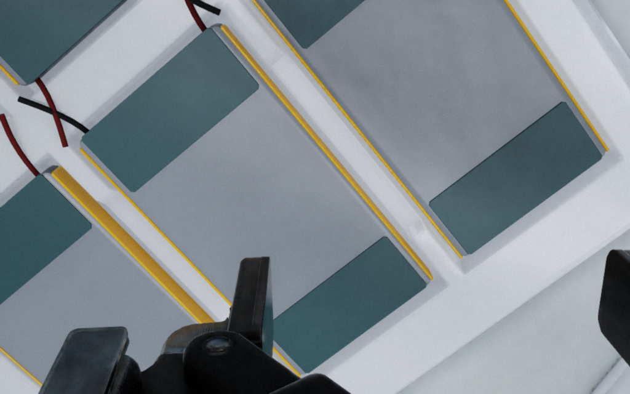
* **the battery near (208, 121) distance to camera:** 22.0 cm
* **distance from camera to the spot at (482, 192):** 23.3 cm
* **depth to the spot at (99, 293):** 23.9 cm
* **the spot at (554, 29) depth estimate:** 21.9 cm
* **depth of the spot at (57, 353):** 24.5 cm
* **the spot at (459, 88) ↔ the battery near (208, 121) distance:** 8.4 cm
